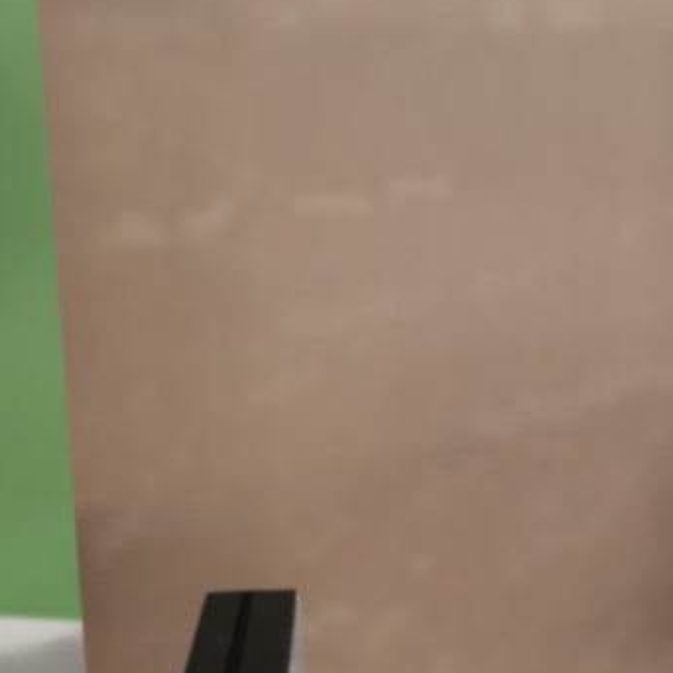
In the pointing direction, the distance still to close between the jaws and pixel (616,534) is 108 mm.
Relative to the gripper, pixel (428,481) is on the right.
Relative to the gripper, pixel (616,534) is on the right.
